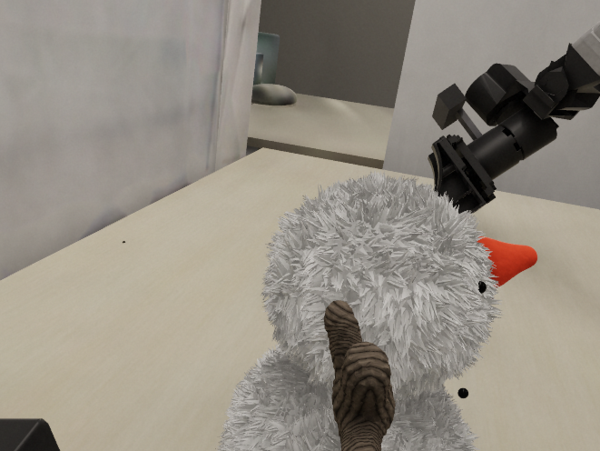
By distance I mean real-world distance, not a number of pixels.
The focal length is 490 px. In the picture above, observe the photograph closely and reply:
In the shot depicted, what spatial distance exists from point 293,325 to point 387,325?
0.128 feet

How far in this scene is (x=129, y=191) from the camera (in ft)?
2.291

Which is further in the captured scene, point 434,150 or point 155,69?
point 155,69

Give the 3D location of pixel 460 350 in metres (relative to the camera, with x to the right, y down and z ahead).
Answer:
(0.064, 0.050, 0.197)

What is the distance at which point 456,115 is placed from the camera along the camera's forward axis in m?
0.676

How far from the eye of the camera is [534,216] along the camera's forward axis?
34.58 inches

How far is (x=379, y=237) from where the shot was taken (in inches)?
7.73

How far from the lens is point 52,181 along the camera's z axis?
0.542m

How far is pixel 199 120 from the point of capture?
0.885 metres

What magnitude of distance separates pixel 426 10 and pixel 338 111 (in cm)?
88.9

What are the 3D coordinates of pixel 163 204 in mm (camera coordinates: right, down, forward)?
(-192, -30, 691)

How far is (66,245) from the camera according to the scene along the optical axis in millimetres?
595

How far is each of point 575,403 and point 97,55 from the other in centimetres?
59.4

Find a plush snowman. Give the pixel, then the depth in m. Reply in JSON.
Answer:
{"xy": [359, 273], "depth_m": 0.189}

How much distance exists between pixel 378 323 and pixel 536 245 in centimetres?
63.2

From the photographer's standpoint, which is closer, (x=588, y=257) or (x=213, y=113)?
(x=588, y=257)

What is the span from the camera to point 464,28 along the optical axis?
1023mm

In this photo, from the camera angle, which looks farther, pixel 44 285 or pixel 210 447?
pixel 44 285
